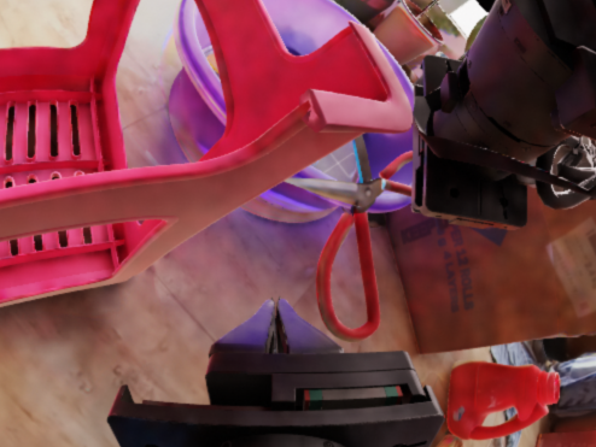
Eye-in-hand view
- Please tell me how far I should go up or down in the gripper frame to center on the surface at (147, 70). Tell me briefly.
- Move 15.8 cm up.
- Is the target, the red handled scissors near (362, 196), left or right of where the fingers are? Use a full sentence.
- The red handled scissors near (362, 196) lie to the gripper's right.
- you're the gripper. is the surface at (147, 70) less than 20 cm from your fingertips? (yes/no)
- No
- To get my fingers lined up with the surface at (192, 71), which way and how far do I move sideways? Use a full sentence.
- The arm's lateral step to align the jaws with the surface at (192, 71) is 6.9 cm to the left.
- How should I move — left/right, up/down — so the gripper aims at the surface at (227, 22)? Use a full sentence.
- In the plane at right angles to the fingers, the tool must move to align with the surface at (227, 22) by 2.5 cm to the left and 15.2 cm up.
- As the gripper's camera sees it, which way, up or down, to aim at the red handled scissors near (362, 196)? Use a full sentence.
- As shown by the wrist cam, the gripper reaches the red handled scissors near (362, 196) in aim by moving up.
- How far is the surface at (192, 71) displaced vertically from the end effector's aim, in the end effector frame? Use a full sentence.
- In the wrist view, the vertical jog that puts the tool tip in line with the surface at (192, 71) is 13.5 cm up.
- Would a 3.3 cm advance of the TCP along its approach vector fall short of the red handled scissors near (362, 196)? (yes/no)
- Yes
